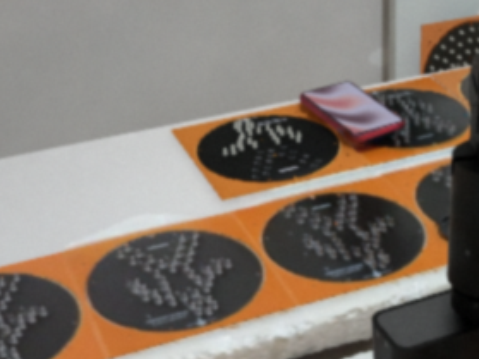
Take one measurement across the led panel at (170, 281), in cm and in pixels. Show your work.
Real size ≈ 20.0 cm
Opposite edges: (86, 305), (264, 255)
Size in pixels = √((264 − 86)² + (305 − 255)²) = 185 px
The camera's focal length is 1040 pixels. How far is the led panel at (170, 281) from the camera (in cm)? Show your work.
Distance from the camera = focal length × real size / size in pixels = 1040 × 20.0 / 185 = 112.4 cm
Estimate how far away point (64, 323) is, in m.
1.053
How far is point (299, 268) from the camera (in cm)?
113.8
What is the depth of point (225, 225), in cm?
120.8
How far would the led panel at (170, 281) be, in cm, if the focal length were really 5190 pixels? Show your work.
Distance from the camera = focal length × real size / size in pixels = 5190 × 20.0 / 185 = 561.1 cm
